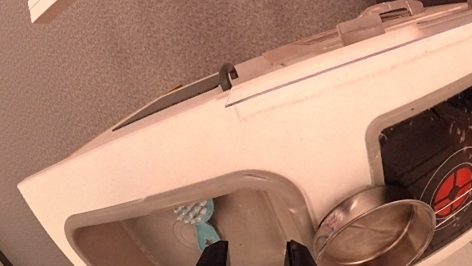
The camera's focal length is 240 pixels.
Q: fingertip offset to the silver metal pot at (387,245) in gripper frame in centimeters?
right: 11.8 centimeters, down: 5.7 centimeters, forward: 4.4 centimeters
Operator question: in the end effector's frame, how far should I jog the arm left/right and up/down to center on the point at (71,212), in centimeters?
left: 17.2 centimeters, down: 3.0 centimeters
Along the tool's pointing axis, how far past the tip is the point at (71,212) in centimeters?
4.5 centimeters
